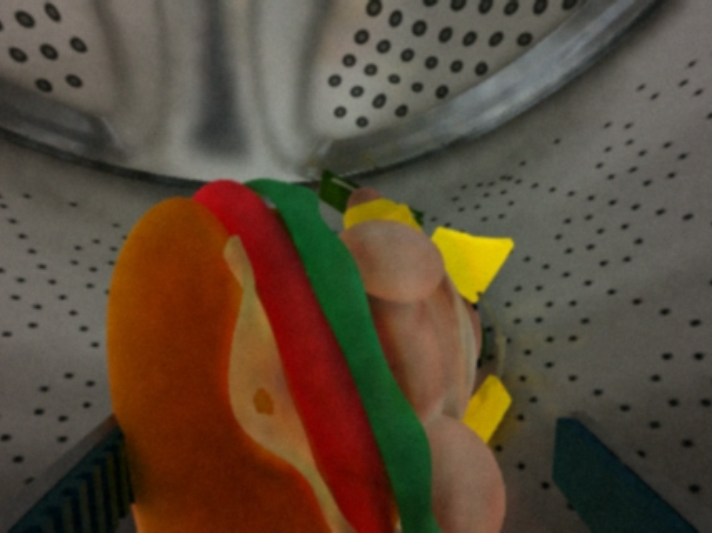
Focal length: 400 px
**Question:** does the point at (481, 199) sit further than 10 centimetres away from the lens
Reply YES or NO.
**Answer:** YES

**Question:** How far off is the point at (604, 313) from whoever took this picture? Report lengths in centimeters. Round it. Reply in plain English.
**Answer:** Roughly 18 centimetres from the viewpoint.

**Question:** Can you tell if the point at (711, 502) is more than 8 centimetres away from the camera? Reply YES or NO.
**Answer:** YES

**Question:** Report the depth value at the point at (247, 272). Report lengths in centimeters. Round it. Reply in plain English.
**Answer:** The camera is 8 centimetres from the point at (247, 272).

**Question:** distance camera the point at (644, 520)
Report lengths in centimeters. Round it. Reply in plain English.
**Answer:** About 7 centimetres.

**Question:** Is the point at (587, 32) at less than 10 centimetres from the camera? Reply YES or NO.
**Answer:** NO

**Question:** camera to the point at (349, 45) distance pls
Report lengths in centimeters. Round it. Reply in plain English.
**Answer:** About 23 centimetres.

